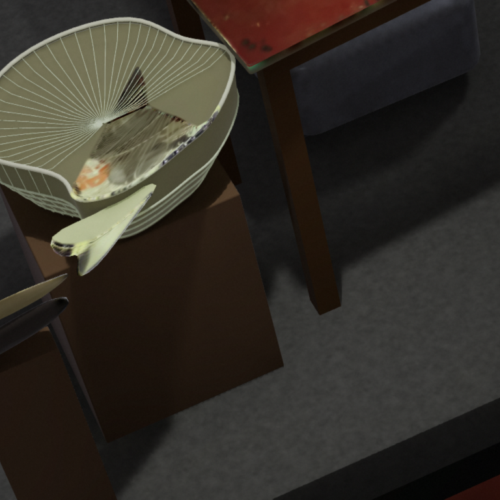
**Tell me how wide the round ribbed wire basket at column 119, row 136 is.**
0.46 m.

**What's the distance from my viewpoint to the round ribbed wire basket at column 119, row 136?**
3.53 m.

